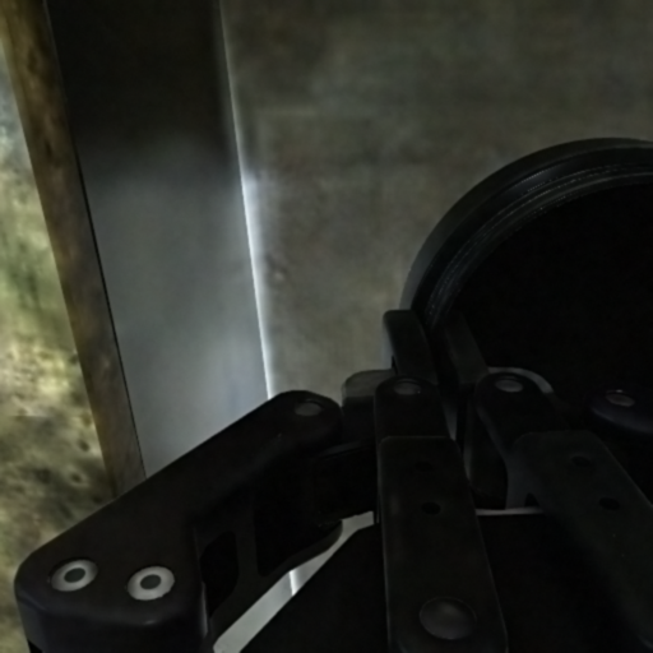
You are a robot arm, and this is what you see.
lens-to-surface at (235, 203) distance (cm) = 30.6
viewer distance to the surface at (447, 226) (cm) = 16.6
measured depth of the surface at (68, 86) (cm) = 18.0
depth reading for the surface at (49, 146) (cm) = 17.2
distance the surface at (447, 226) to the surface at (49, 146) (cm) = 9.9
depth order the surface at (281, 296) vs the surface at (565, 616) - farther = surface at (281, 296)
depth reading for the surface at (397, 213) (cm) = 31.4
